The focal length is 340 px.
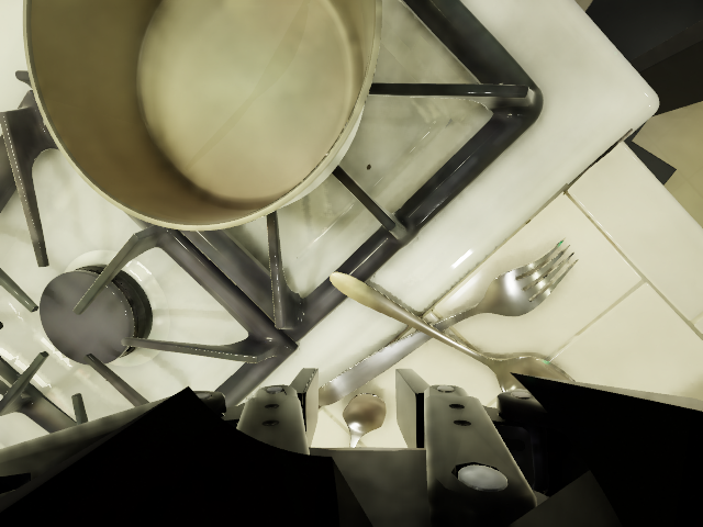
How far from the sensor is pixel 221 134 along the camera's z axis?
20.4cm

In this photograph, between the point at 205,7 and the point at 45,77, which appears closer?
the point at 45,77

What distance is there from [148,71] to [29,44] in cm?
5.9

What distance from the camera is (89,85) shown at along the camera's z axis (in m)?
0.174

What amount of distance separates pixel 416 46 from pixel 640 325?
234 millimetres

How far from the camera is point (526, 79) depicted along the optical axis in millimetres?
200

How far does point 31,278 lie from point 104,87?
0.732 ft

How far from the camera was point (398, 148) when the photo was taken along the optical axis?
24.9 centimetres

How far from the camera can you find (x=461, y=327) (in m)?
0.236

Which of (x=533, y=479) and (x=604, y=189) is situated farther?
(x=604, y=189)

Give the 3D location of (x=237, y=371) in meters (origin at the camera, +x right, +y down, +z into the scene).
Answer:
(-0.090, 0.086, 0.269)

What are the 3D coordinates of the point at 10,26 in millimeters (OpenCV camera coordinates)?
(-236, -164, 236)

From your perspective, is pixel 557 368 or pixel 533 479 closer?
pixel 533 479

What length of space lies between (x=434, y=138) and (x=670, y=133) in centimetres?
121.4

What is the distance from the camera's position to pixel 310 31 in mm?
188

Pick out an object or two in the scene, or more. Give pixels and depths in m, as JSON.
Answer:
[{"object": "burner grate", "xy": [264, 345], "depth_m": 0.248}, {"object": "small silver spoon", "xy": [363, 422], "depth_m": 0.254}, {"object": "silver fork", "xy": [510, 292], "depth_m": 0.210}, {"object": "large silver spoon", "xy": [391, 307], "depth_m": 0.231}]

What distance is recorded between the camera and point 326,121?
0.643ft

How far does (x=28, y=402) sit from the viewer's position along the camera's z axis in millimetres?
292
